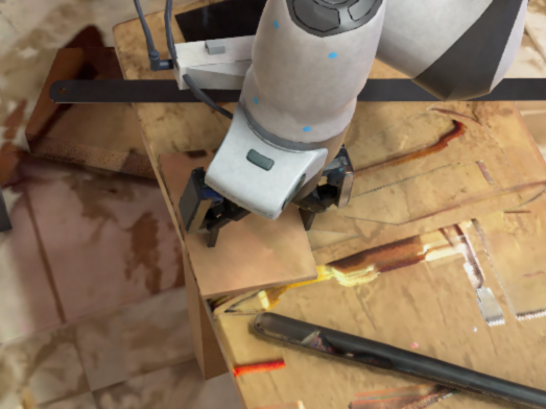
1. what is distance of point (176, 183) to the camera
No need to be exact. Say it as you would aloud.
one hundred thirteen centimetres
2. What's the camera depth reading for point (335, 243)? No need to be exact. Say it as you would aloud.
one hundred twelve centimetres
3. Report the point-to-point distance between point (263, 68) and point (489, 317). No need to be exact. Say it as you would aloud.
thirty-six centimetres
